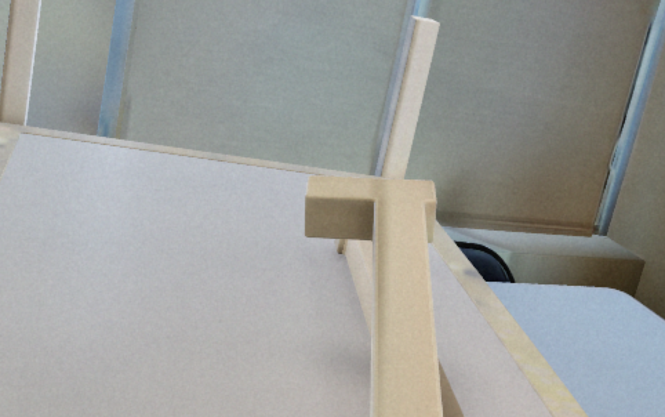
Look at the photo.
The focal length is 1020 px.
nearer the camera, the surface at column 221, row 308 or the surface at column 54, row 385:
The surface at column 54, row 385
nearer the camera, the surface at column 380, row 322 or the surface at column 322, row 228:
The surface at column 380, row 322
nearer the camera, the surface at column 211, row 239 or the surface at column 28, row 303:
The surface at column 28, row 303
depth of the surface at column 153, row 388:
342 mm
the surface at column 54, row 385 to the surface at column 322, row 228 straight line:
100 mm
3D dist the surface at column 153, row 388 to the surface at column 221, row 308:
75 mm
